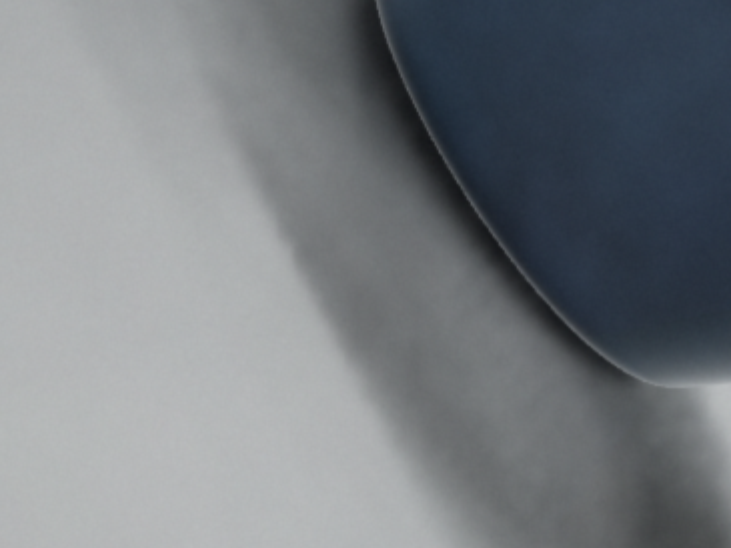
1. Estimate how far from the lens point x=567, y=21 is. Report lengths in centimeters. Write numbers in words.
Twenty-five centimetres
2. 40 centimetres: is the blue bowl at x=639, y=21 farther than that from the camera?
No
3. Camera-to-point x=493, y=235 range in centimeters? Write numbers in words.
Twenty-eight centimetres
